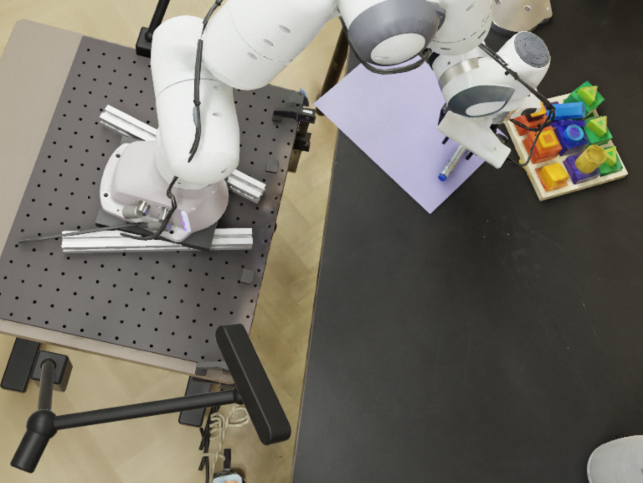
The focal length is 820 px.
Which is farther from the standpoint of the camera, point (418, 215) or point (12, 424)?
point (12, 424)

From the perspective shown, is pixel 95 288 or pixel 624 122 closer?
pixel 95 288

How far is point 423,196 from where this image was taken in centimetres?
162.4

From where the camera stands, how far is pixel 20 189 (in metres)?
1.488

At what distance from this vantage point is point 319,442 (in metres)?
1.420

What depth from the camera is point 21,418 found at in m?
2.036

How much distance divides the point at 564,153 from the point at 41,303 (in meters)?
1.063

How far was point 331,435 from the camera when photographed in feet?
4.684

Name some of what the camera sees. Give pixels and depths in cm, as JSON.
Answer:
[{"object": "golden yellow cylinder", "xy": [596, 152], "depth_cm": 164.2}, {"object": "blue block", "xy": [570, 148], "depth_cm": 166.7}, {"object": "purple block", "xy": [578, 177], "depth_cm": 165.8}]

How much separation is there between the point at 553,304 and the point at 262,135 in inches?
26.01

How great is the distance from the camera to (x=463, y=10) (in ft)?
3.389

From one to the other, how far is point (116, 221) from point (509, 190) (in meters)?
0.781

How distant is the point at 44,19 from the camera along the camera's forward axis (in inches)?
96.14

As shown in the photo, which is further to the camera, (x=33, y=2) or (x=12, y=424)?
(x=33, y=2)

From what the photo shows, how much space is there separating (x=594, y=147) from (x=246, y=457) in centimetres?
114.5

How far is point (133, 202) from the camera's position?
142.2 centimetres

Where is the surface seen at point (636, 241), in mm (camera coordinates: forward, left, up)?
(1674, -653, -1)

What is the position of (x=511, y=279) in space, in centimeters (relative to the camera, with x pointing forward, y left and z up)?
(159.4, -37.3, -7.5)
